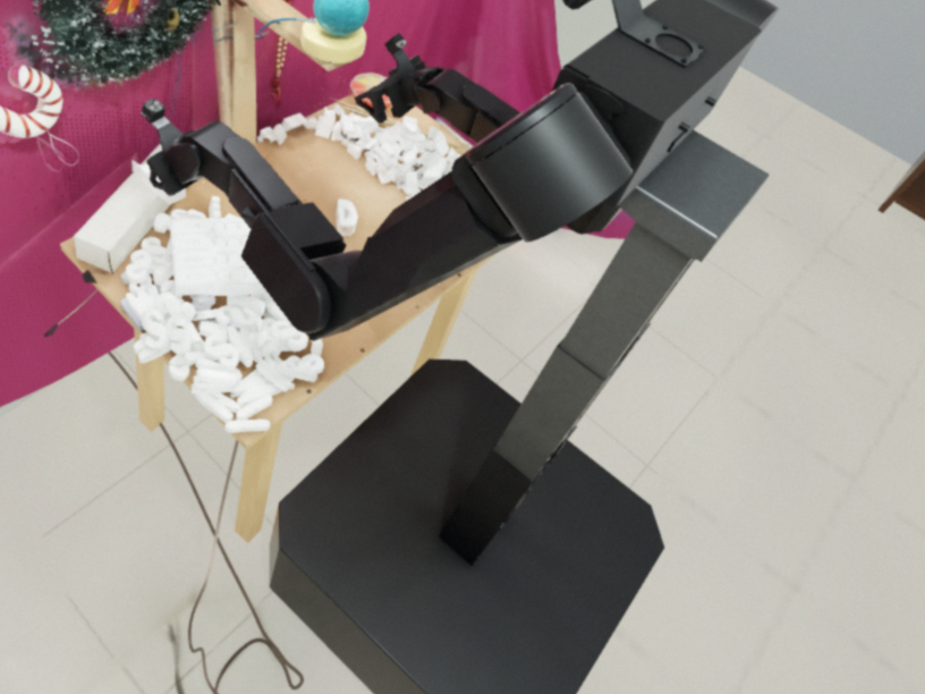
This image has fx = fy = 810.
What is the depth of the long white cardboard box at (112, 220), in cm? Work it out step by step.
Actual size ≈ 8.6 cm
Opposite edges: (98, 209), (138, 242)
Size in the image = √((138 - 98)² + (242 - 209)²) = 52 px
Depth = focal length × actual size / size in the image = 810 × 8.6 / 52 = 134.0 cm
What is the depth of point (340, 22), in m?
1.213
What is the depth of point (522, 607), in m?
1.488
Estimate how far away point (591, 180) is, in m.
0.719
